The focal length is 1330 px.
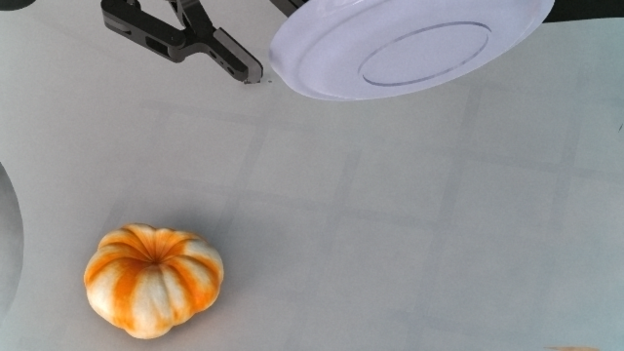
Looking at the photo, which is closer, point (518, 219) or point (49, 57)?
point (518, 219)

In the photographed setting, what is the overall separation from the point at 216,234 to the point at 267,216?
0.147 ft

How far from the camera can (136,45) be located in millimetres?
1246

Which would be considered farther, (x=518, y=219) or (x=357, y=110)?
(x=357, y=110)

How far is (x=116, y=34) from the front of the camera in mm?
1258

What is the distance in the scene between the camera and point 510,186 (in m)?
1.108

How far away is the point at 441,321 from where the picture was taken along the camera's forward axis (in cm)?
101.4

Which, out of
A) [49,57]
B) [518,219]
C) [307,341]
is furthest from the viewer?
[49,57]

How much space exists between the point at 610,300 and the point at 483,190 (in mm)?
147

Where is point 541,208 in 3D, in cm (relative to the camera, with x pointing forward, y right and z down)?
(109.0, 18.9, 2.7)

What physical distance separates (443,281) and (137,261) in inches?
9.38

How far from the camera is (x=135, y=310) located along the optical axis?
98.4cm

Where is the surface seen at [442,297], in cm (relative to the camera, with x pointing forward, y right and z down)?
(102.9, 10.1, 9.5)

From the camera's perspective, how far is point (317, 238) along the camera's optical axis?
1075 mm

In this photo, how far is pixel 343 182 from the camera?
1.117m

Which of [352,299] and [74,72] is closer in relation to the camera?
[352,299]

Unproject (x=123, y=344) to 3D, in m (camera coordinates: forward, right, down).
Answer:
(1.008, -0.143, 0.129)

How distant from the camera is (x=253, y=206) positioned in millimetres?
1101

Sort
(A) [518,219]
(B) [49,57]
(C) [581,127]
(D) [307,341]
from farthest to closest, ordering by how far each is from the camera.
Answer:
(B) [49,57], (C) [581,127], (A) [518,219], (D) [307,341]

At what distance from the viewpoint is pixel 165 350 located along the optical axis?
1003 mm

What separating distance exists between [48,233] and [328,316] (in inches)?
9.69

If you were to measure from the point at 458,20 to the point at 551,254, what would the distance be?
1.006ft

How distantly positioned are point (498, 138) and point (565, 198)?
0.086 m
